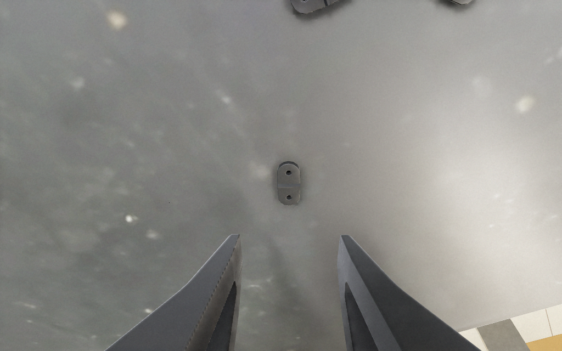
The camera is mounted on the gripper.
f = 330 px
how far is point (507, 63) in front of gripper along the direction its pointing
4.4 cm.
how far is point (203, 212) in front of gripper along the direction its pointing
4.4 cm.
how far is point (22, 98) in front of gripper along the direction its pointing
4.4 cm.
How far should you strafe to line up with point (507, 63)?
Right: 7.9 cm.
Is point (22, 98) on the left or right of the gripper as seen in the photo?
Left.
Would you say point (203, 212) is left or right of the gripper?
Left.
